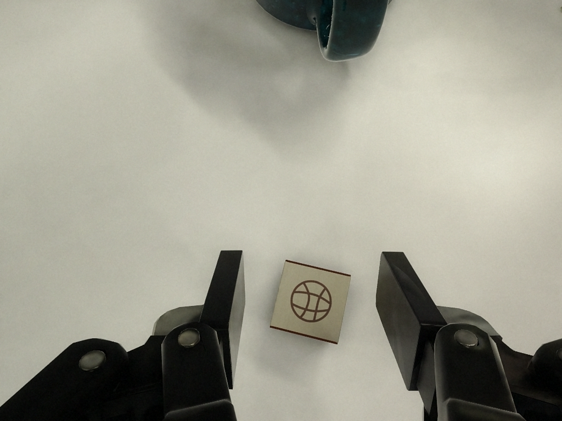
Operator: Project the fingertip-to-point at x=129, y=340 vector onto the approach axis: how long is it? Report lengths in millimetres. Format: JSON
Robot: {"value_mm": 40}
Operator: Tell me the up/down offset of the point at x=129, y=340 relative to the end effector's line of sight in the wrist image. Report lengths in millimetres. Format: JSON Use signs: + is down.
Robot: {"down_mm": 64}
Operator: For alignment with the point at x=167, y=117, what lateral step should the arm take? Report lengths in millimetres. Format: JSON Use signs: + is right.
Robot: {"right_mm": -75}
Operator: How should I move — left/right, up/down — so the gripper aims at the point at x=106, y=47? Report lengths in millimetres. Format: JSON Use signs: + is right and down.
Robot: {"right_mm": -115, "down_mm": -70}
